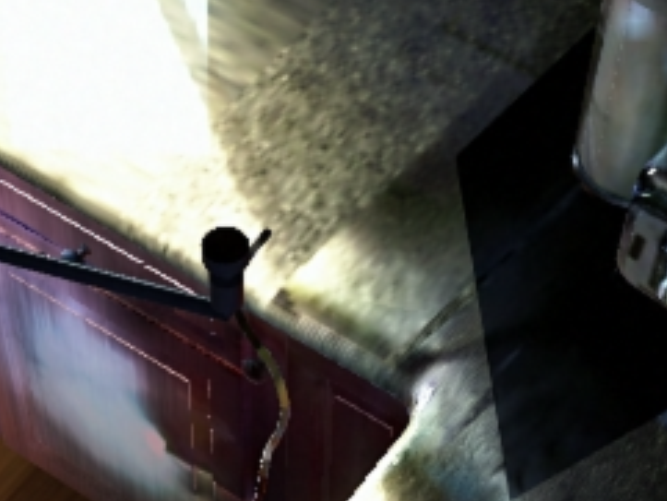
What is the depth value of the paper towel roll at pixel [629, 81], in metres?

about 1.89 m

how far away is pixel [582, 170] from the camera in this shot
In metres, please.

about 2.05 m

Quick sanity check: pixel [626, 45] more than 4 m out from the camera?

no

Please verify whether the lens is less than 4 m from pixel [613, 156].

yes

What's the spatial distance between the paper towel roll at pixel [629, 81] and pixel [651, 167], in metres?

about 0.10 m

